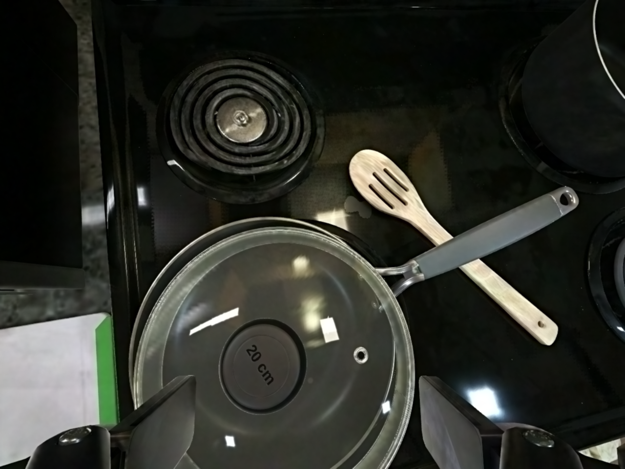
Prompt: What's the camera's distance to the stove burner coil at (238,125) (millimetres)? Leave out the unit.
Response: 302

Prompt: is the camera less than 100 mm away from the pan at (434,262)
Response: No.

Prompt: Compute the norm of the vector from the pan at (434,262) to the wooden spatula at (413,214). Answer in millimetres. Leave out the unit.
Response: 92

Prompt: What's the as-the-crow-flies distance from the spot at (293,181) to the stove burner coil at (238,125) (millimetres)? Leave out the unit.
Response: 83

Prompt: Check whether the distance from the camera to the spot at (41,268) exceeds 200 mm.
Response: Yes.

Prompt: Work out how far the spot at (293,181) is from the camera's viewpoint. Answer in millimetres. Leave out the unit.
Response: 308

